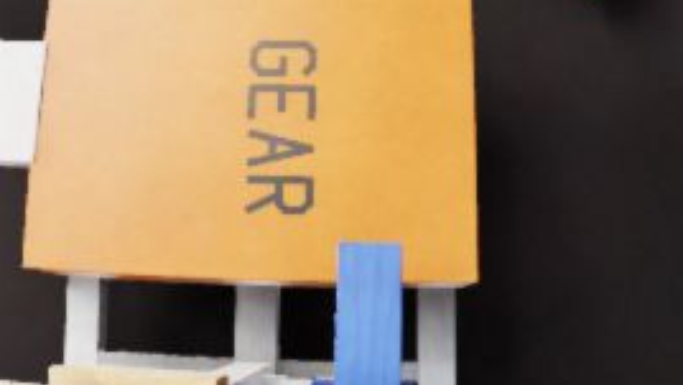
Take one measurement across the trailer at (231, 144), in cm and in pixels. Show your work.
Real size: about 14.1 cm
Edges: (28, 194), (473, 85)
Apparent size = sqrt((473 - 28)^2 + (194 - 85)^2) = 458 px
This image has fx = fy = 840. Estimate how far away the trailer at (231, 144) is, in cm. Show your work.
Distance = focal length * real size / apparent size = 840 * 14.1 / 458 = 25.9 cm
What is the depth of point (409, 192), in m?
0.243
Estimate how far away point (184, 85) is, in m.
0.252
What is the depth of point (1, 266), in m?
0.307
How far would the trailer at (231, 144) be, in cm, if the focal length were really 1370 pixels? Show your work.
Distance = focal length * real size / apparent size = 1370 * 14.1 / 458 = 42.2 cm
